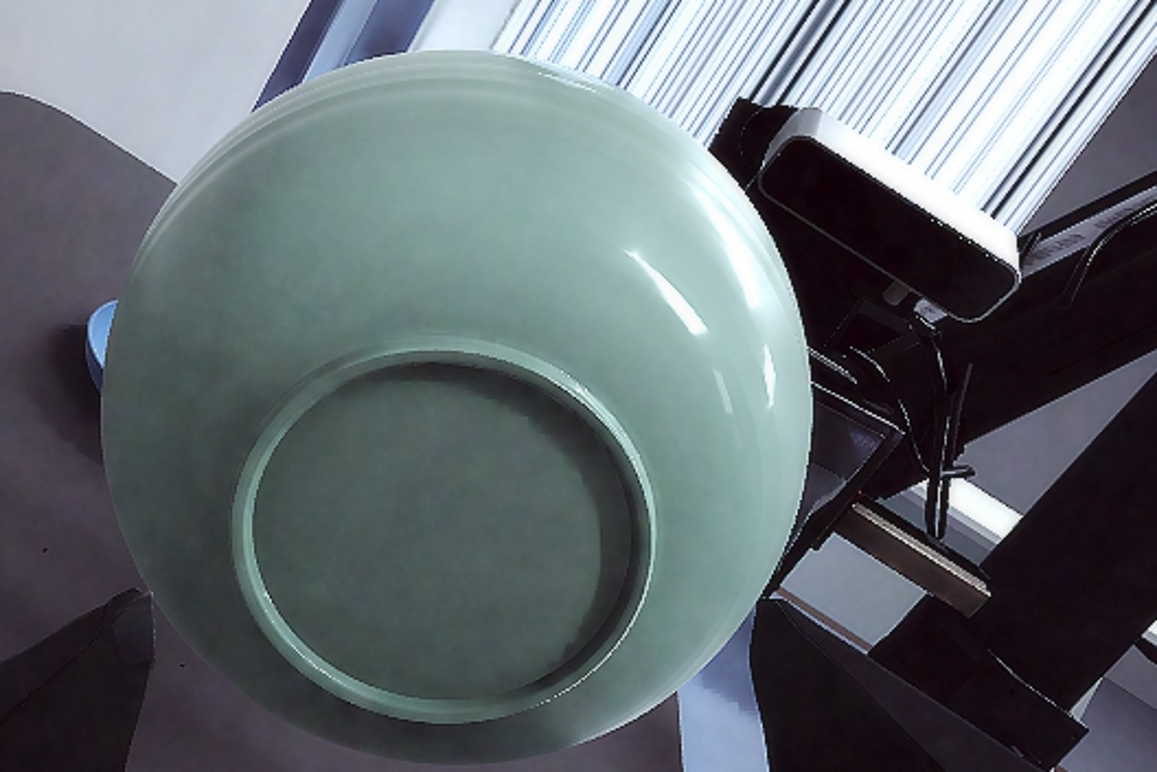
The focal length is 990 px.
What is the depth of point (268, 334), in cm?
14.0
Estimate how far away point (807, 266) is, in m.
0.302
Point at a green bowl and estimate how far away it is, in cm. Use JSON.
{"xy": [461, 373], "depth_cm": 13.7}
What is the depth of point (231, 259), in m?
0.145
